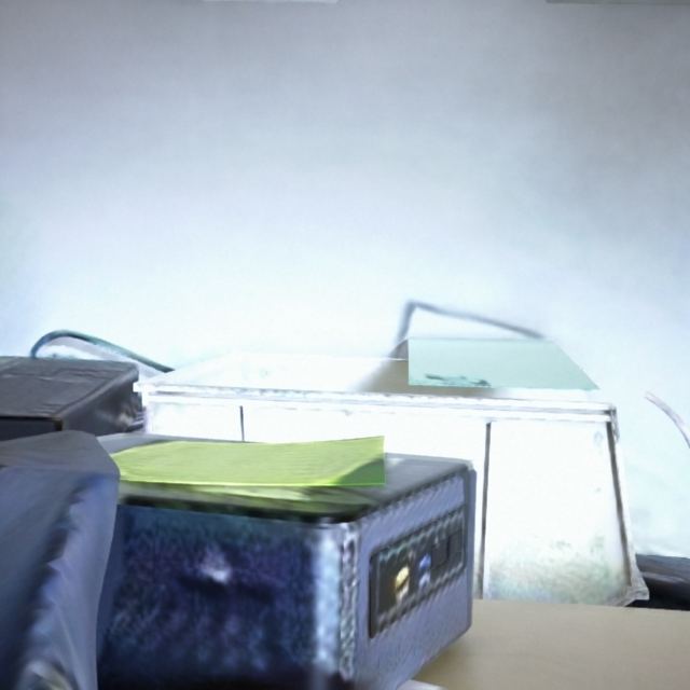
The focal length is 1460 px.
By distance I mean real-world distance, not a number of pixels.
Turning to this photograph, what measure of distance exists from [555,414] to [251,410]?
0.712 feet

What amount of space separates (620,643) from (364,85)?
1121 mm

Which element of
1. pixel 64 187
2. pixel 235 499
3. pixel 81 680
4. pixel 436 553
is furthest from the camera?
pixel 64 187

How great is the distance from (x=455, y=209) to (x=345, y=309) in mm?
150

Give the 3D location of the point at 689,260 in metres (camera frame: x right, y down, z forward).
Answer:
(0.336, -0.083, 1.428)

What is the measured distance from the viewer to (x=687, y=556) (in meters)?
1.437

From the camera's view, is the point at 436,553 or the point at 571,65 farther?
the point at 571,65

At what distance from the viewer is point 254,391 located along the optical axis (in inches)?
40.93

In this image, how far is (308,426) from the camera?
105.1 cm

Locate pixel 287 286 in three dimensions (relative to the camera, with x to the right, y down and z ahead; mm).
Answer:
(-59, -60, 1493)

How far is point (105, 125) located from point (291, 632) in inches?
50.02

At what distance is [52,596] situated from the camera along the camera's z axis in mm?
266

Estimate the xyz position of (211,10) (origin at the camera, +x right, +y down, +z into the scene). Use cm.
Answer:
(-13.6, -34.3, 149.7)

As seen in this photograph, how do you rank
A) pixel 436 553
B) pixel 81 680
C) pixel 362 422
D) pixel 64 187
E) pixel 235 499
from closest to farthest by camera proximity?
pixel 81 680 < pixel 235 499 < pixel 436 553 < pixel 362 422 < pixel 64 187

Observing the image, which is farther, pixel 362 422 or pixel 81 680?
pixel 362 422

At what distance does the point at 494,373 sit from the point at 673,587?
217 millimetres

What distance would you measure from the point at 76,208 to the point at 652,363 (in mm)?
612

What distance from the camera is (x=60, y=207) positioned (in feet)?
5.020

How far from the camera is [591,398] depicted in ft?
4.748

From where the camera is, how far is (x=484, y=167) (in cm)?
145.7

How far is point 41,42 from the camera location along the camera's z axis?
1.528 metres

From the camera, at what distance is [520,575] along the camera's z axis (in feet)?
3.412

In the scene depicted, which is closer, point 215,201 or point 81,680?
point 81,680
